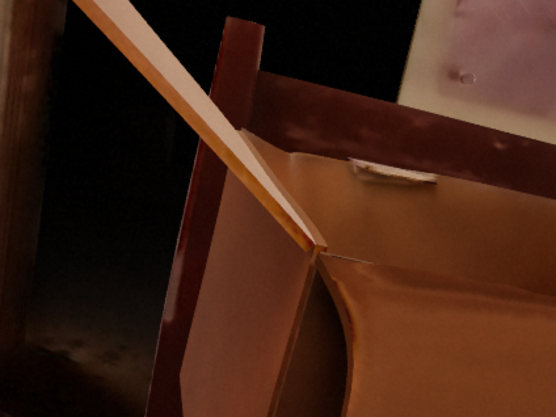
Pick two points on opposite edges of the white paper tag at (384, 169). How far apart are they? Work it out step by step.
Physical size ≈ 5.1 cm
Opposite edges: (355, 163), (439, 181)
Size in pixels = √((439 − 355)² + (181 − 163)²) = 86 px
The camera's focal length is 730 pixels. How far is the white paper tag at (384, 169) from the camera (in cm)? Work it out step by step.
Depth = focal length × physical size / size in pixels = 730 × 5.1 / 86 = 43.3 cm
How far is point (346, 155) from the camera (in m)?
0.58
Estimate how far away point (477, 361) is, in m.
0.16
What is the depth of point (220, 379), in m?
0.27
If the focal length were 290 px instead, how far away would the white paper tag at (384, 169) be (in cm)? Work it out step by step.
Depth = focal length × physical size / size in pixels = 290 × 5.1 / 86 = 17.2 cm
